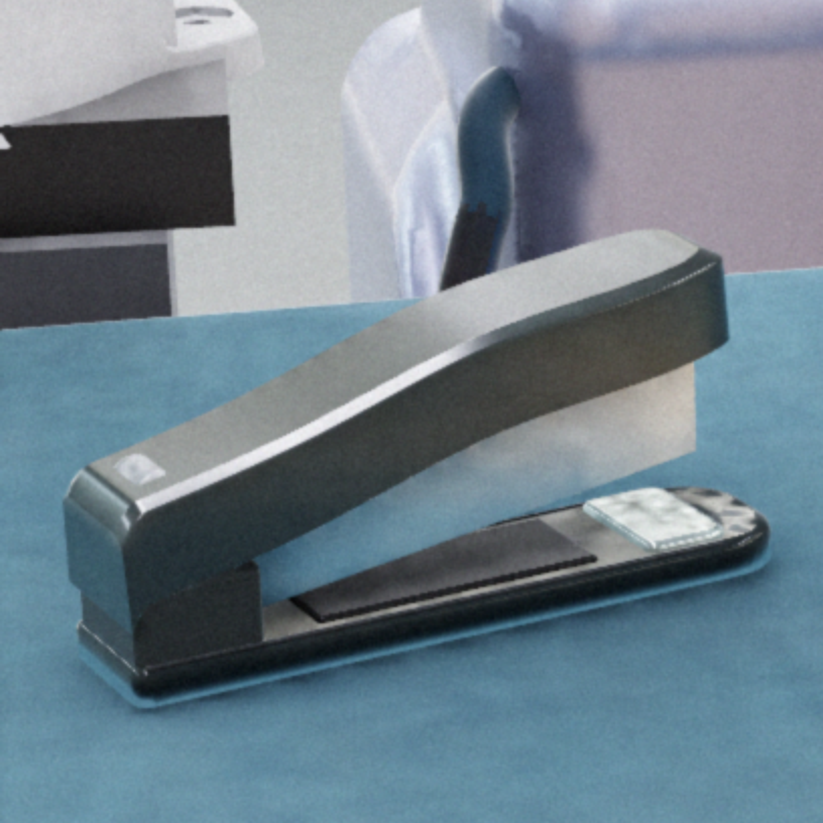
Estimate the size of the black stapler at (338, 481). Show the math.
True size: about 11.3 cm
Endpoints: (66, 542), (695, 401)
Size in pixels = sqrt((695 - 66)^2 + (542 - 401)^2) = 645 px
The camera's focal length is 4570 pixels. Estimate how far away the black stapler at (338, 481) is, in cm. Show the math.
Depth = focal length * true size / size in pixels = 4570 * 11.3 / 645 = 80.1 cm
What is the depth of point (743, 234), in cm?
114.0
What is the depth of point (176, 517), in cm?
74.5
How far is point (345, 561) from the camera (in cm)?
77.0
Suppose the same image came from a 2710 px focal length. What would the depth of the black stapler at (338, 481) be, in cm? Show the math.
Depth = focal length * true size / size in pixels = 2710 * 11.3 / 645 = 47.5 cm
